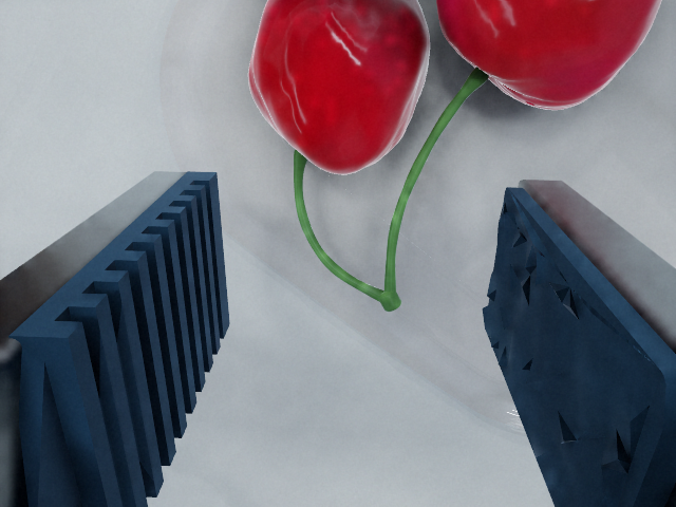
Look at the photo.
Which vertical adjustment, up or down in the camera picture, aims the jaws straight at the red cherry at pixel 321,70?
up
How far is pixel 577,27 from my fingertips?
4 centimetres
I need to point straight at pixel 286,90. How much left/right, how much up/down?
1 centimetre left, 2 centimetres up
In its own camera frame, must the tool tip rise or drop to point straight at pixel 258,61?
up
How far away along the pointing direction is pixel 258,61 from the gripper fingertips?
2 centimetres
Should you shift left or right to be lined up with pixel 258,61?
left
